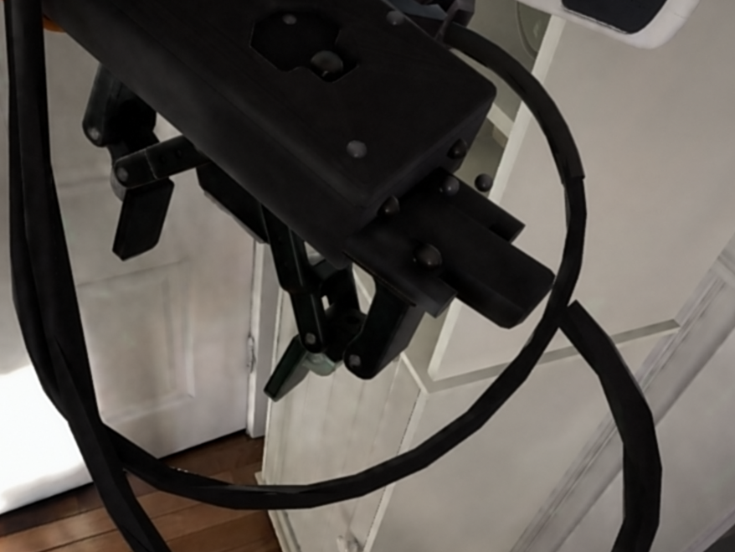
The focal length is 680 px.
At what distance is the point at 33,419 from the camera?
113.8 centimetres

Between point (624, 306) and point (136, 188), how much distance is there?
516 millimetres

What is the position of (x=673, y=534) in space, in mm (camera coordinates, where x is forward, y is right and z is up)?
(795, 356, -303)

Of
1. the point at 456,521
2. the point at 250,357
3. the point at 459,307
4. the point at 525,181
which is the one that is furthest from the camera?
the point at 250,357

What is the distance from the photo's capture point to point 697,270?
26.37 inches

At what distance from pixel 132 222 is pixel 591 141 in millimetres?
322

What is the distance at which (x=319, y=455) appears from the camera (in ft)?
3.252

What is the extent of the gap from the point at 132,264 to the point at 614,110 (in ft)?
2.564

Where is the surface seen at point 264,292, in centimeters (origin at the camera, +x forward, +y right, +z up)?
(119.6, -18.4, -3.1)

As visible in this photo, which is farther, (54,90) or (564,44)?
(54,90)

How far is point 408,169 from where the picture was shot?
10.8 centimetres

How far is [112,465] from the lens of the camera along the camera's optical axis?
11.1 centimetres

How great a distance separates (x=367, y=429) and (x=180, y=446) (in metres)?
0.748

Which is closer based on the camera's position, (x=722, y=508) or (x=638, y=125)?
(x=638, y=125)

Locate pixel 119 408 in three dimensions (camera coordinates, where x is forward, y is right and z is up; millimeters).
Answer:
(1244, -468, -249)

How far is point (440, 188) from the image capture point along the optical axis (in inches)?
4.62

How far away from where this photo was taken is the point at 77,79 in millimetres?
820

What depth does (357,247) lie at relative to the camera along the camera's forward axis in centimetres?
10.8

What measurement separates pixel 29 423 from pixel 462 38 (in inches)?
46.34

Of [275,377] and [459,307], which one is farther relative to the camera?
[459,307]

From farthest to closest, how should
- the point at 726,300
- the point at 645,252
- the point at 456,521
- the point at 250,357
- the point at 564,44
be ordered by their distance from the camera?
the point at 250,357 > the point at 456,521 > the point at 726,300 > the point at 645,252 > the point at 564,44

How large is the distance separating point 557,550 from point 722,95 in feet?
2.403

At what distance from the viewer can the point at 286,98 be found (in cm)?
10.7
